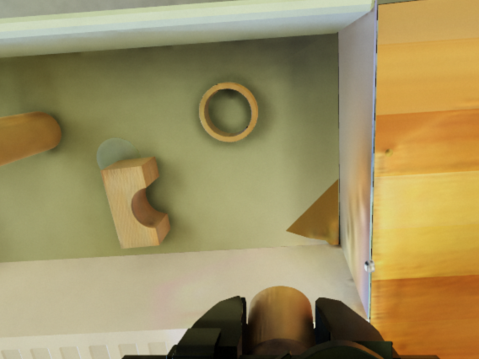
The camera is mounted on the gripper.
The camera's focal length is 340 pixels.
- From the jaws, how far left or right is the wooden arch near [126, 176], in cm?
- 10.5 cm left
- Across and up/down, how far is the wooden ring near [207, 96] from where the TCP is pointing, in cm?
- 4.8 cm left and 12.2 cm up
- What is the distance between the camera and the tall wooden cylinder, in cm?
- 20.6 cm
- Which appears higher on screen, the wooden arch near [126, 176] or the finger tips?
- the wooden arch near [126, 176]
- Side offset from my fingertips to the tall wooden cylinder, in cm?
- 16.2 cm left
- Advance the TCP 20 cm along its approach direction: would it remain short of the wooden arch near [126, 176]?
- no
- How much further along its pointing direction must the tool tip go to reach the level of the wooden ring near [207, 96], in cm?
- 8.2 cm
